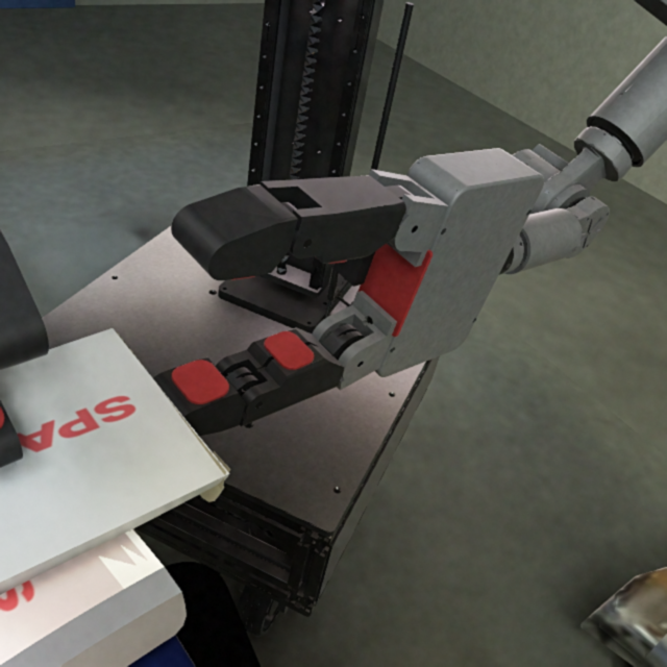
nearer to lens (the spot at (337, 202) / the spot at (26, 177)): spot at (337, 202)
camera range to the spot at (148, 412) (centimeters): 41.5
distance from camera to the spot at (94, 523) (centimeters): 35.2
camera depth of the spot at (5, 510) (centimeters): 34.9
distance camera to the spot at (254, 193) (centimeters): 39.3
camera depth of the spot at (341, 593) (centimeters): 120.5
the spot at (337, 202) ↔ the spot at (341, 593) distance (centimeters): 94.7
